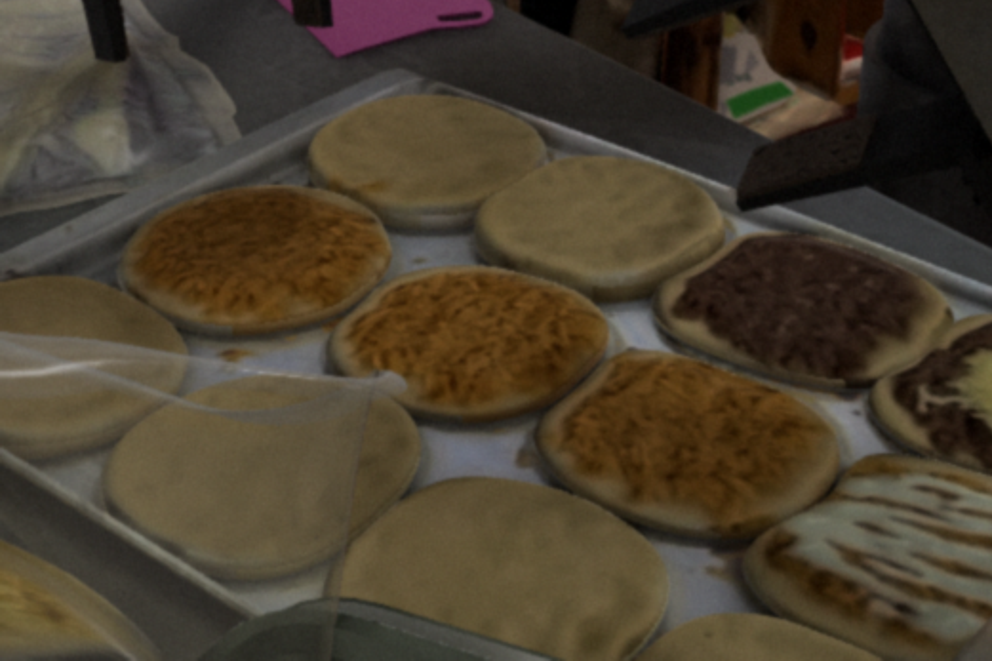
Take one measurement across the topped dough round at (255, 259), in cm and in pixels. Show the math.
True span: about 10.6 cm
Edge pixels: (118, 277), (389, 243)
Apparent span = sqrt((389 - 118)^2 + (277 - 243)^2) = 273 px
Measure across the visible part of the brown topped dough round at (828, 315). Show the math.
True span: about 10.3 cm
Edge pixels: (683, 272), (932, 347)
Apparent span = sqrt((932 - 683)^2 + (347 - 272)^2) = 260 px
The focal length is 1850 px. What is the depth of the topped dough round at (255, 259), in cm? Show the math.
Distance from the camera = focal length * true span / apparent span = 1850 * 10.6 / 273 = 71.8 cm
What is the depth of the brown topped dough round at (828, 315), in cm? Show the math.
Distance from the camera = focal length * true span / apparent span = 1850 * 10.3 / 260 = 73.3 cm
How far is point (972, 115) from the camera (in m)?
0.535
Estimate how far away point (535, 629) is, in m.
0.554
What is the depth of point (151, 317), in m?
0.694
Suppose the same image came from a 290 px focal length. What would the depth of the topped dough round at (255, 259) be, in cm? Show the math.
Distance from the camera = focal length * true span / apparent span = 290 * 10.6 / 273 = 11.3 cm
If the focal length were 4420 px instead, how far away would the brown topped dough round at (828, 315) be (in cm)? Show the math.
Distance from the camera = focal length * true span / apparent span = 4420 * 10.3 / 260 = 175.1 cm
